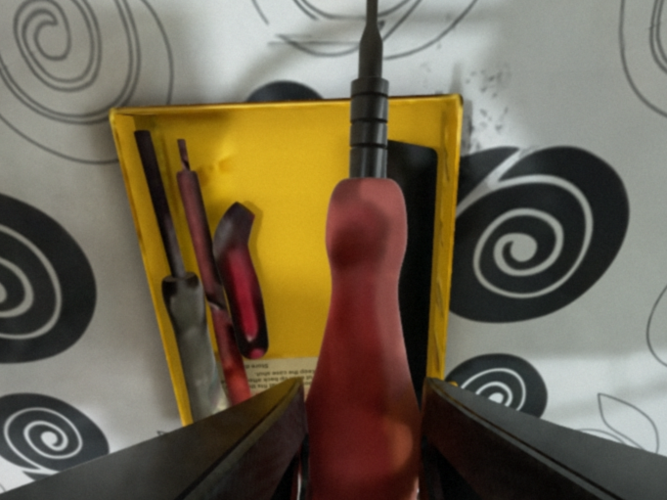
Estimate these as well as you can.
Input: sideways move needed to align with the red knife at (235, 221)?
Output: About 1.6 in left, I think.
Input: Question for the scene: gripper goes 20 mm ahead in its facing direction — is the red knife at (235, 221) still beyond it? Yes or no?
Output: Yes
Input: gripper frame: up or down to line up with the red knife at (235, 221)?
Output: It's up in the gripper's frame.
